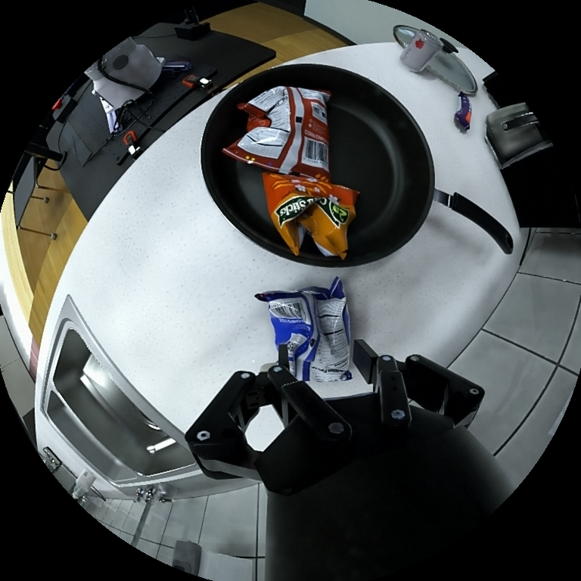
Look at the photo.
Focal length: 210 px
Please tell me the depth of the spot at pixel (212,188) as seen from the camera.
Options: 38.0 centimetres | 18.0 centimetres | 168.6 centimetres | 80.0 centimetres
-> 18.0 centimetres
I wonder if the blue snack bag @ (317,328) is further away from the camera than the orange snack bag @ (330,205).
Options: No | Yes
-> Yes
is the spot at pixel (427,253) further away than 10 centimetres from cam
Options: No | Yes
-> Yes
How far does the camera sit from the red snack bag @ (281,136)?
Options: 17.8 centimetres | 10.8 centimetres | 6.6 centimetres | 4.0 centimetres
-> 17.8 centimetres
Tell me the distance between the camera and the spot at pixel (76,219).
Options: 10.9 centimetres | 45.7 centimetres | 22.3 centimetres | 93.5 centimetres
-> 93.5 centimetres
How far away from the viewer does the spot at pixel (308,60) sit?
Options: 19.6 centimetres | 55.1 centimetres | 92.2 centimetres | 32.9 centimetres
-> 19.6 centimetres
